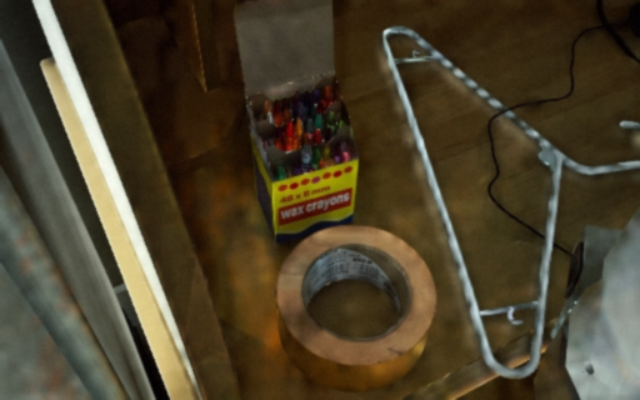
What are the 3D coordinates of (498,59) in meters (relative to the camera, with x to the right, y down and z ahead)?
(0.195, -0.154, 0.710)

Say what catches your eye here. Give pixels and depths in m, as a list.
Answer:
- tape roll (306, 265): 0.486 m
- white coat hanger (556, 159): 0.612 m
- power cord (600, 14): 0.737 m

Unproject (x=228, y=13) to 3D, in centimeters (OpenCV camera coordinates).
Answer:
(-10.2, -20.7, 72.0)

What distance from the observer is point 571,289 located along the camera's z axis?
0.309m

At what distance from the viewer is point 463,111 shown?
25.94 inches

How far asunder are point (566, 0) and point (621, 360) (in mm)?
661

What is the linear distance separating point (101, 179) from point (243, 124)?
0.144 m

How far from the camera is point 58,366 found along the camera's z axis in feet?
0.534

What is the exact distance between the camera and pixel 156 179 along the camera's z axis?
0.299 meters

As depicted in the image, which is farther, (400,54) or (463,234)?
(400,54)

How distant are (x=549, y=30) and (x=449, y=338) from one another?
1.369ft

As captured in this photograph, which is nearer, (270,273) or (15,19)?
(270,273)

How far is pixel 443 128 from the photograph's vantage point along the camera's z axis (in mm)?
644

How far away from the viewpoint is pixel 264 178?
51.6cm

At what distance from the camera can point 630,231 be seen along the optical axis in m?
0.211

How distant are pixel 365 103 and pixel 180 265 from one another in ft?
1.280

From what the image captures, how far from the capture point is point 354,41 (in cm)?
72.3

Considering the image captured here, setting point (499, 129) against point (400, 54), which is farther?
point (400, 54)
